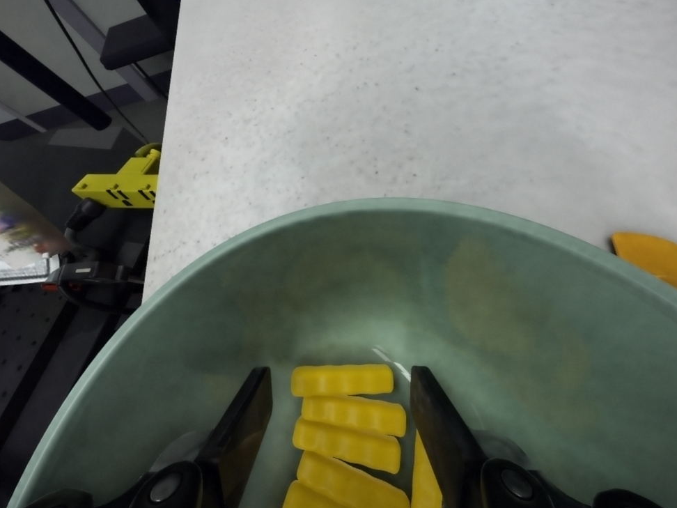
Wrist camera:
What's the 3D distance pixel <158, 266> to pixel <581, 166>? Answer: 31.5 centimetres
How far away from the viewer does pixel <127, 136> sit? Answer: 105.2 centimetres
Let me know whether pixel <388, 435> is farther from the camera than 23 centimetres. Answer yes or no. Answer: no
What's the z-distance of pixel <12, 46> from the camera? Answer: 40.0 centimetres
